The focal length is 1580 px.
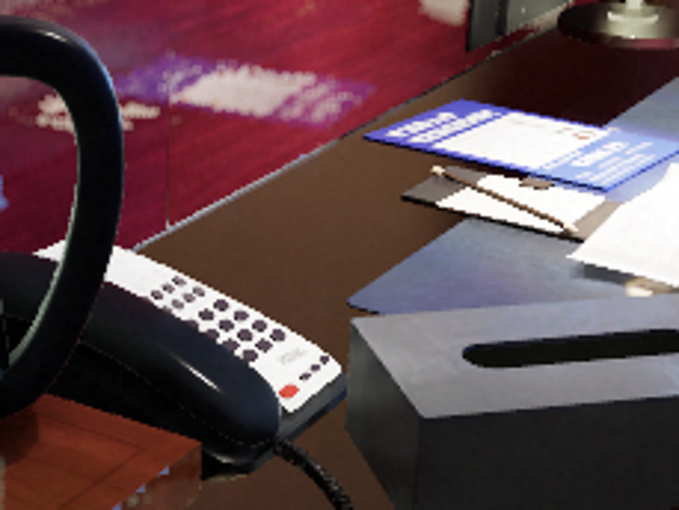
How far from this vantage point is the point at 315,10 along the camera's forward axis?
145.7 cm

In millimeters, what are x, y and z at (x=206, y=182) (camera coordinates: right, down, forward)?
(-114, -62, 1344)

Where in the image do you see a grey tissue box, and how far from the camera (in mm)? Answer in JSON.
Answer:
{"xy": [478, 395], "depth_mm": 875}

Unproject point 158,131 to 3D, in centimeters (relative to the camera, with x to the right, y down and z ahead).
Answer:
(-14.5, -9.9, 125.9)

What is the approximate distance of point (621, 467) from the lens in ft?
2.948

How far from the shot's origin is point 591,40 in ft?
6.441

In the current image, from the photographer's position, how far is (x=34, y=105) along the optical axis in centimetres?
110.4

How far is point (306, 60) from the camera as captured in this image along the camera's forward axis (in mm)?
1462

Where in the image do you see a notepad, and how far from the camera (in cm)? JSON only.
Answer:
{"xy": [567, 209], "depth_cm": 136.3}

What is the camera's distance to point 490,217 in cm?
133.8

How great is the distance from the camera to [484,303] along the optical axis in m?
1.182

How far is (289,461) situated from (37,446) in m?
0.174

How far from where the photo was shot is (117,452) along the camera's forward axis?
787 mm

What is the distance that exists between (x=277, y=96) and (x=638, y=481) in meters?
0.627
